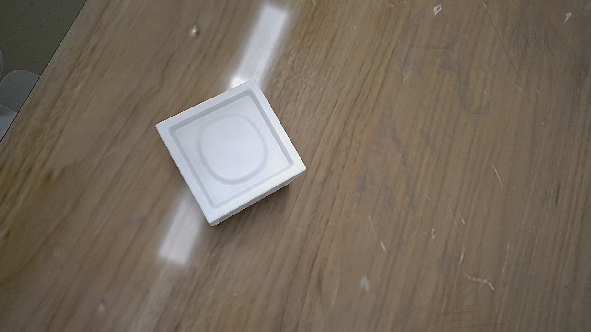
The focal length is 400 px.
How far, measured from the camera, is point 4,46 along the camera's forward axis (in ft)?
3.481

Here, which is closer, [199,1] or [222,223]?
[222,223]

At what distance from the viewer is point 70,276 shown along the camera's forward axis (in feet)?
0.714

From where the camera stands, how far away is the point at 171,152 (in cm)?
18.6

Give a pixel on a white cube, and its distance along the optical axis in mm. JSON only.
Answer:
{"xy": [234, 171], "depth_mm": 190}

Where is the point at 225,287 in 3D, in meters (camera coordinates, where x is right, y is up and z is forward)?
(-0.040, -0.070, 0.231)

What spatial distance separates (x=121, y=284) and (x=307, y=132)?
0.139 meters

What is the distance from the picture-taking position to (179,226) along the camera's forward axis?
0.761 feet

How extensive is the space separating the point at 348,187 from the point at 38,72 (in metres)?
1.110

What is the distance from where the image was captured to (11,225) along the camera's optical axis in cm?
21.7

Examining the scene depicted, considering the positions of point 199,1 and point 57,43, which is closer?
point 199,1

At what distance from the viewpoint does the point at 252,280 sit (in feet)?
0.768

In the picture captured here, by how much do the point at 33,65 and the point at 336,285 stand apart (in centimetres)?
114.3

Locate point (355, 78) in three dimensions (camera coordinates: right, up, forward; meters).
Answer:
(0.041, 0.058, 0.268)

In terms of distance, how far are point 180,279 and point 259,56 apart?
0.144 meters

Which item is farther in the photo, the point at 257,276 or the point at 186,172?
the point at 257,276

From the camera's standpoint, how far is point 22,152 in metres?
0.224

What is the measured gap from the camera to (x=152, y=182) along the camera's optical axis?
23.4 cm
